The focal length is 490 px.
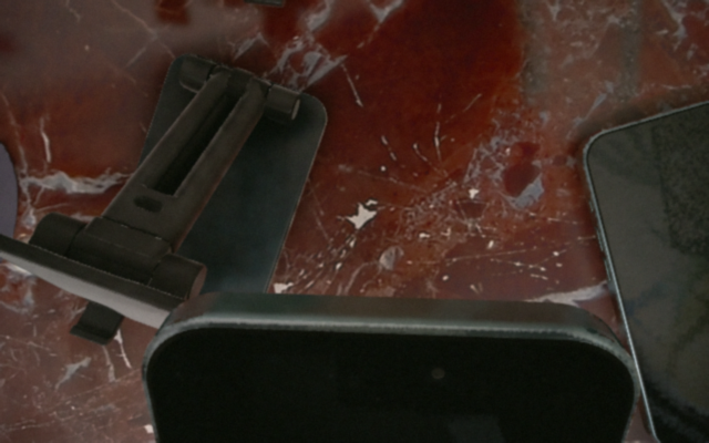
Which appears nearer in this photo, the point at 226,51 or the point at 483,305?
the point at 483,305

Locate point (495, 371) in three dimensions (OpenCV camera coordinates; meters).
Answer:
(0.019, 0.020, 0.067)

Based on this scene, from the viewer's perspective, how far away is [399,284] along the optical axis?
8.97 inches

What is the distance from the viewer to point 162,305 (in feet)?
0.421

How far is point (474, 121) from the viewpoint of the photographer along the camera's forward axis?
22.3 cm

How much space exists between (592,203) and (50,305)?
0.250m

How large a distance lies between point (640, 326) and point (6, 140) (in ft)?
0.976

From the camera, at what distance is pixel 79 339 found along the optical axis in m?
0.232

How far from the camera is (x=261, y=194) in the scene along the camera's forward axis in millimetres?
216

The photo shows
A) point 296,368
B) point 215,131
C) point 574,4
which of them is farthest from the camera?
point 574,4

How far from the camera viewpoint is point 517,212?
225 mm

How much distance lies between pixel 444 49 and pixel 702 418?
200mm

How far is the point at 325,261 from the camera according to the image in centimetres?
22.8

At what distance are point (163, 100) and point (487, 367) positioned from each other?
19.3cm

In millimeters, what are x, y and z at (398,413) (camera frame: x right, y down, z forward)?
(6, 28, 71)

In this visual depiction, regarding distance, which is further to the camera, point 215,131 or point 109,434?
point 109,434

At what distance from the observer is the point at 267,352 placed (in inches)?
2.67
